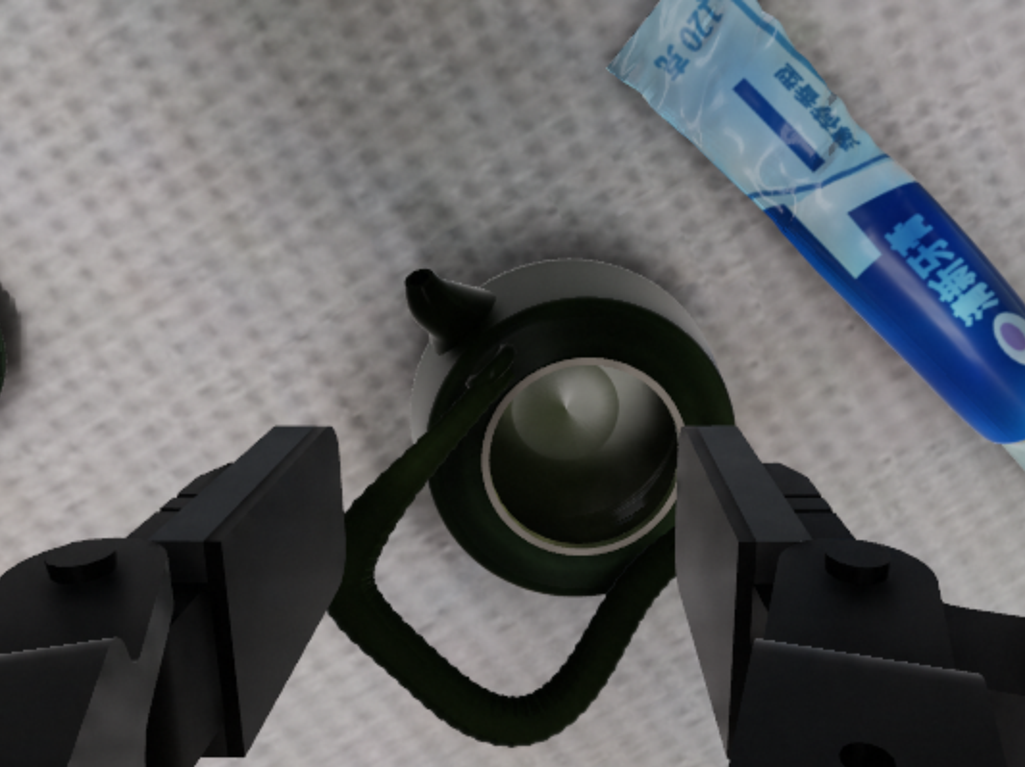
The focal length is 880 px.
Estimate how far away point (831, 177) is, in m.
0.266
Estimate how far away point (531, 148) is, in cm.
27.1
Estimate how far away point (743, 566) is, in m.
0.077
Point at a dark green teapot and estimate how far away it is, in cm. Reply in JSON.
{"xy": [604, 395], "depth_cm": 28.8}
